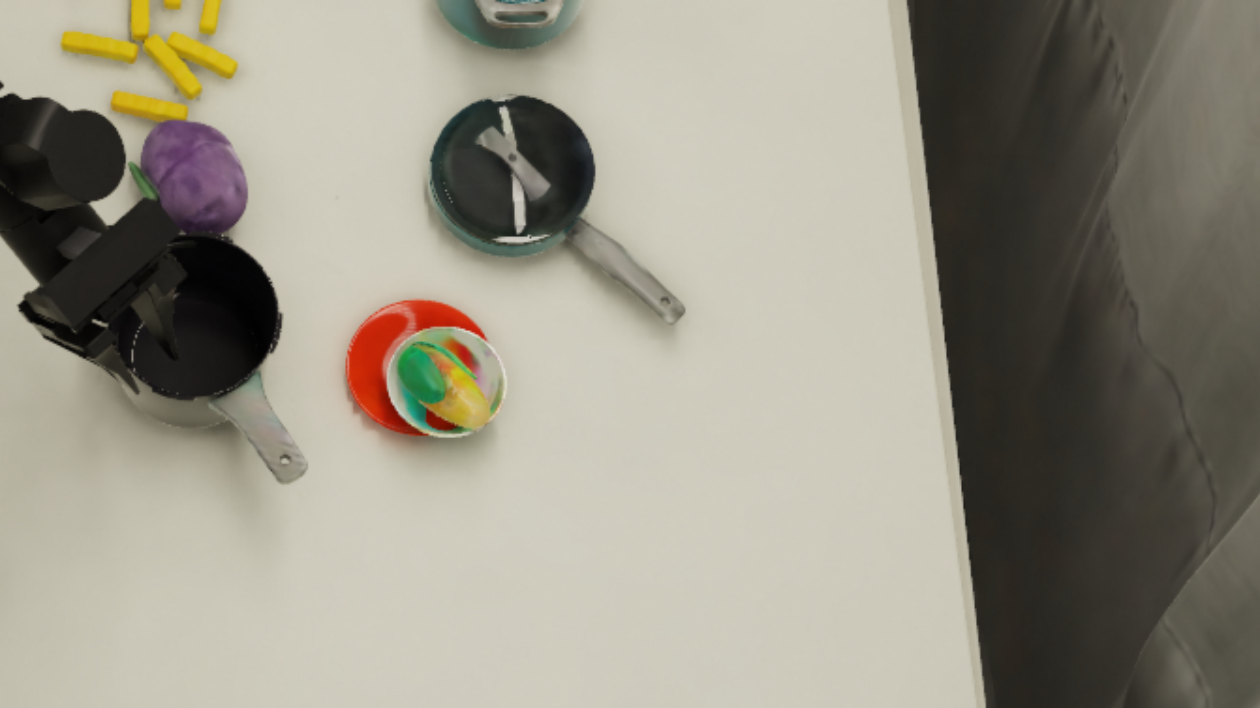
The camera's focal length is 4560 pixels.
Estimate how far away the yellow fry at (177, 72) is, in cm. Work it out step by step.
Physical size: about 5.4 cm
Edge pixels: (148, 38), (197, 95)
Size in pixels = sqrt((197 - 148)^2 + (95 - 38)^2) = 75 px
Distance = focal length * physical size / size in pixels = 4560 * 5.4 / 75 = 328.3 cm
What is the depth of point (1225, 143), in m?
2.96
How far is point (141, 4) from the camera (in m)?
3.16
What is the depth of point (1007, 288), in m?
3.72
